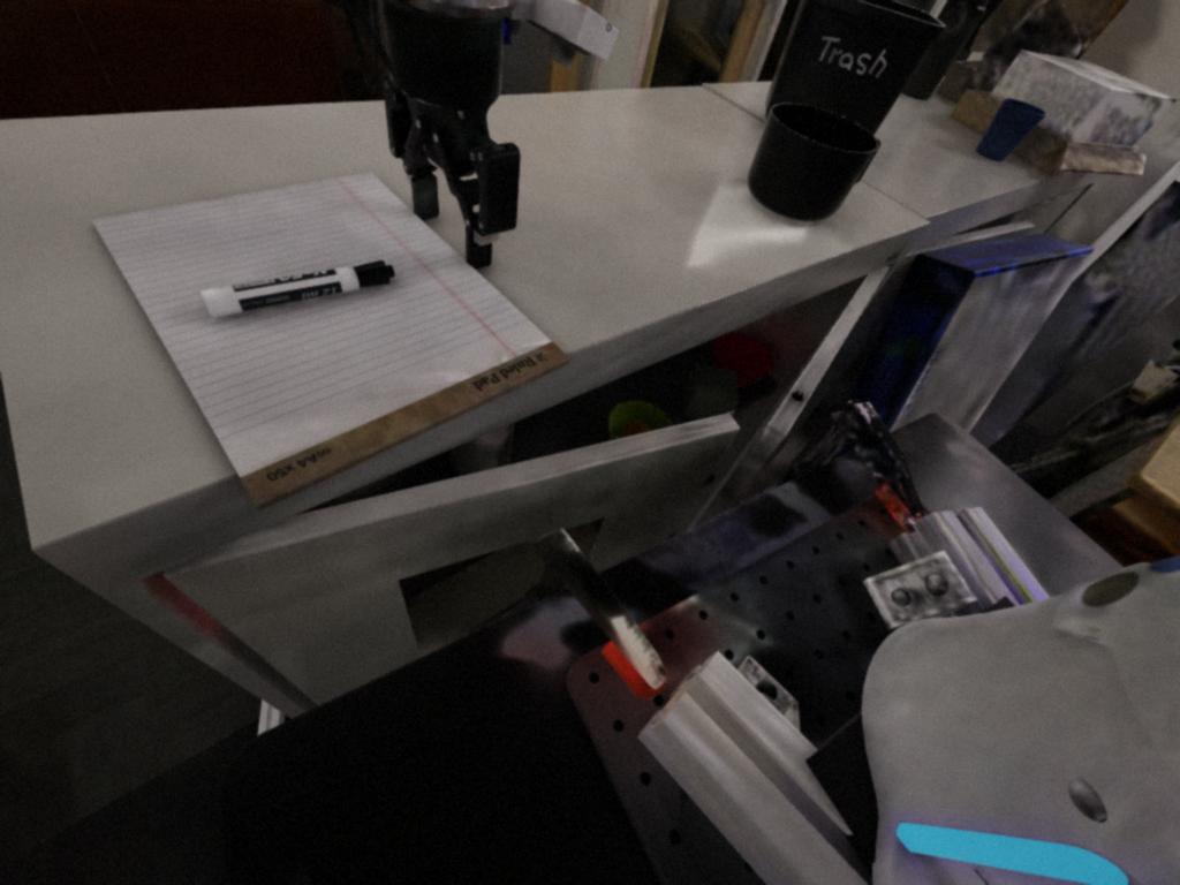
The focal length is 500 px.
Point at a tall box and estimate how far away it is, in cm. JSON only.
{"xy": [982, 320], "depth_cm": 81.7}
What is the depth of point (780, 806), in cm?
20.5
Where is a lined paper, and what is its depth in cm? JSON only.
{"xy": [341, 370], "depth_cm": 32.3}
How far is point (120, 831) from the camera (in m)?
0.92
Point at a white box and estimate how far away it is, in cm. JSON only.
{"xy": [1097, 101], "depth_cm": 85.7}
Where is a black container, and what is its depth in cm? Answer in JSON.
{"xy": [800, 168], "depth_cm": 54.4}
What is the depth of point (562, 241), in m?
0.48
